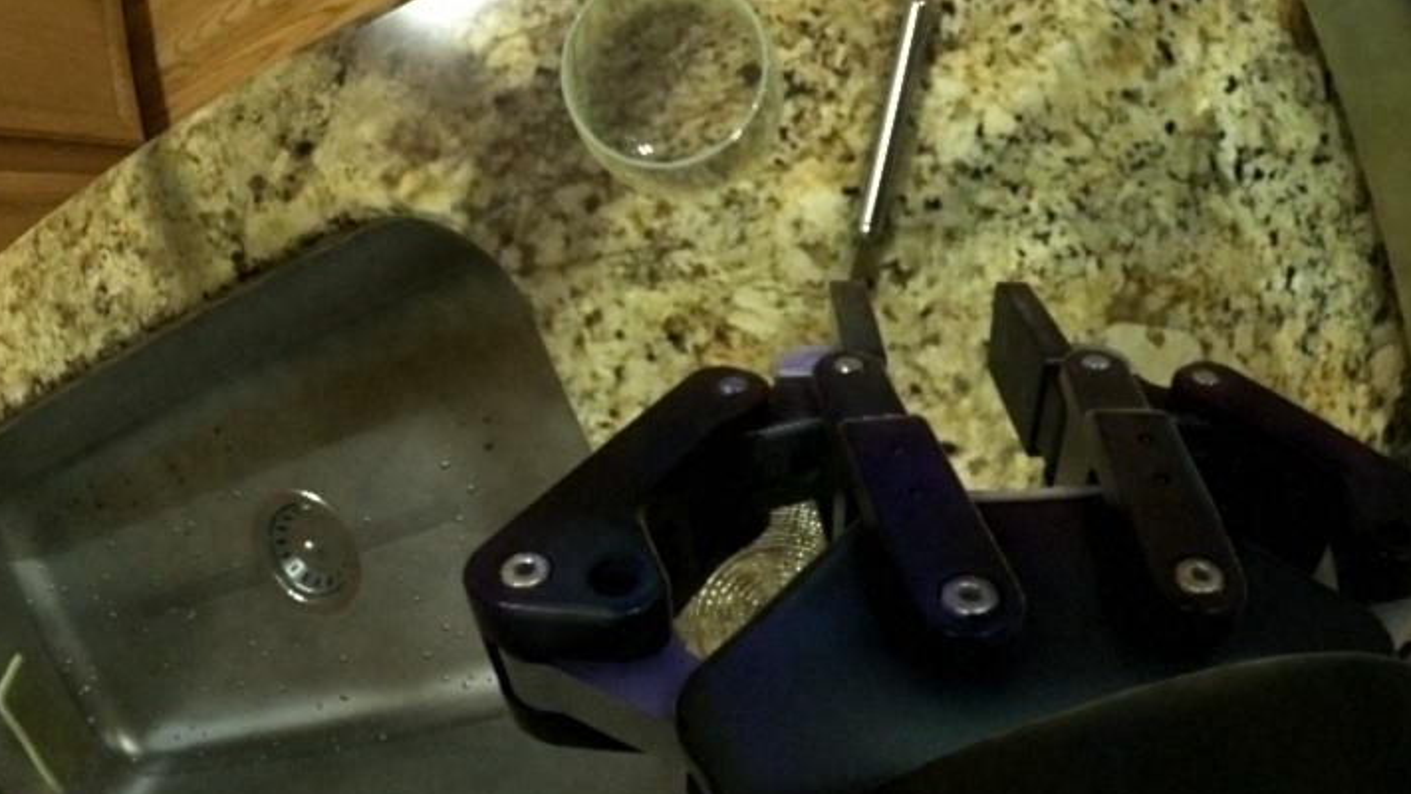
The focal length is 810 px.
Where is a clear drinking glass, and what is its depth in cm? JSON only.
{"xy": [701, 90], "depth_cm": 34.8}
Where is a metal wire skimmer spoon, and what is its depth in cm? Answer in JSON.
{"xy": [899, 76], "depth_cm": 34.4}
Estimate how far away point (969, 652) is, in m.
0.072
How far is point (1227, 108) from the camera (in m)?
0.373
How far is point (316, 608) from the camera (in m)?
0.568
